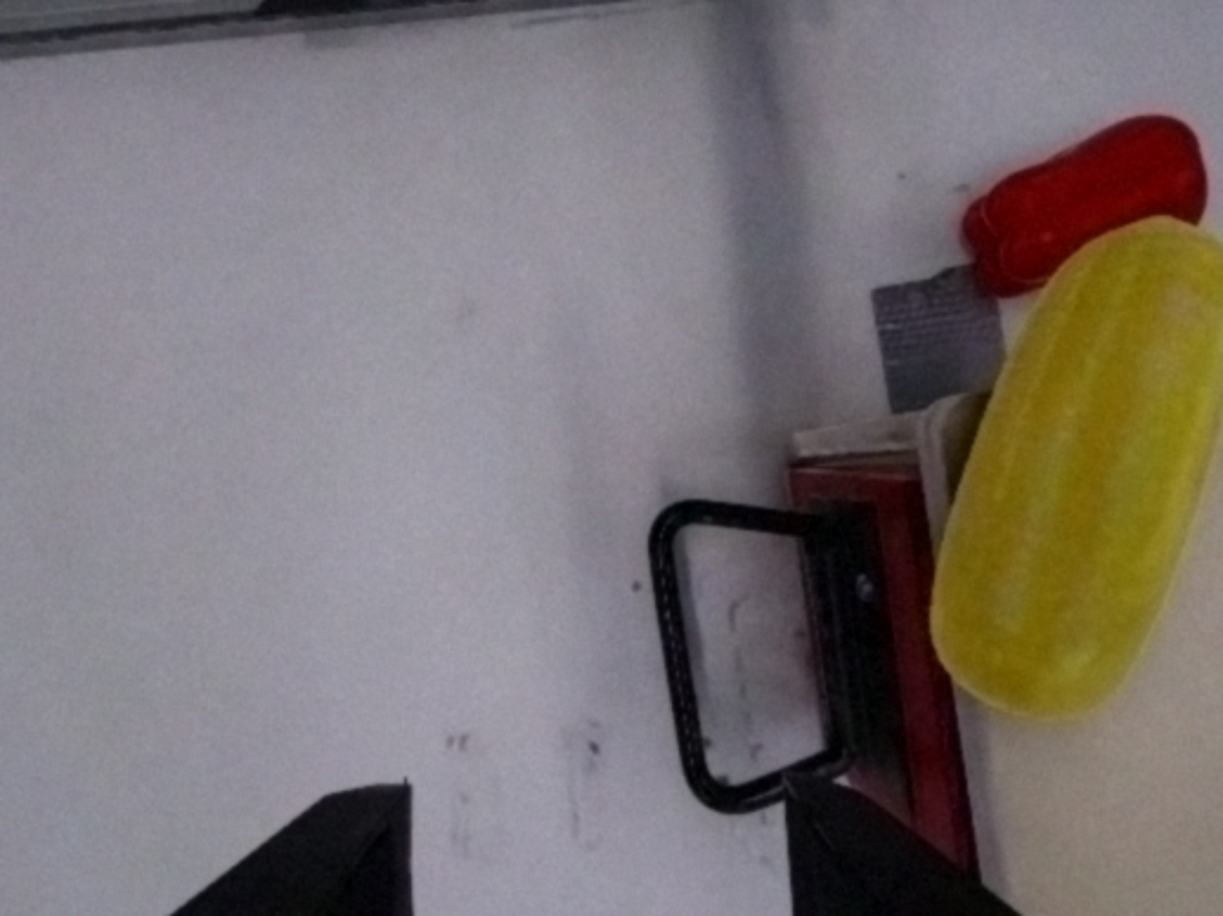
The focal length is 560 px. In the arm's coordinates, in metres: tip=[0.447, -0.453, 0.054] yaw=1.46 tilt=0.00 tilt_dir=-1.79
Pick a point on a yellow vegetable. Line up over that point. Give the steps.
Yellow vegetable: pixel (1089, 519)
Going straight down, the gripper lands at: (596, 614)
Error right in the image ≈ 0.077 m
Error up in the image ≈ 0.050 m
Image right, in the arm's axes = (cos(yaw), sin(yaw)) = (cos(1.46), sin(1.46)) = (0.111, 0.994)
Image up, in the arm's axes = (-sin(yaw), cos(yaw)) = (-0.994, 0.111)
Move = error right × image right + error up × image up = 0.077 × (0.111, 0.994) + 0.050 × (-0.994, 0.111) = (-0.041, 0.082) m
Goal = tip + move = (0.447, -0.453) + (-0.041, 0.082) = (0.406, -0.371) m
Length of the move = √((-0.041)² + 0.082²) = 0.092 m
Lined up to begin with (within 0.02 m)? 0.092 ≥ 0.02, so no
